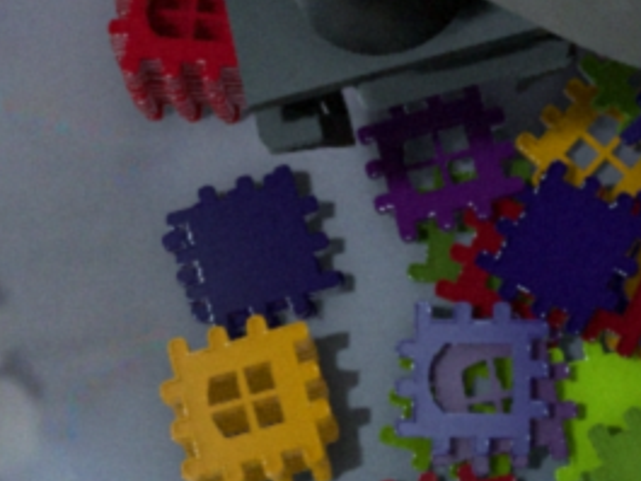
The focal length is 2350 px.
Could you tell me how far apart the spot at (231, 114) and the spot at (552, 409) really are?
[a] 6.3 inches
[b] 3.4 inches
[a]
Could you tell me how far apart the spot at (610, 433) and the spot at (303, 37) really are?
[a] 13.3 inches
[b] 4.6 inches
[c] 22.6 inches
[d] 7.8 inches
[d]
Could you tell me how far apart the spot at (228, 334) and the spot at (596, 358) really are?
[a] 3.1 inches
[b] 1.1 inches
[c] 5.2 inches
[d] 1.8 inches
[c]
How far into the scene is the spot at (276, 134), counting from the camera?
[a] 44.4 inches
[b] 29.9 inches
[b]
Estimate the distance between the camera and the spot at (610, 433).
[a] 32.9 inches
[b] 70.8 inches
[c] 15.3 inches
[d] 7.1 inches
[a]
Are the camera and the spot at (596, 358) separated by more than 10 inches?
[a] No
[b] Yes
[b]
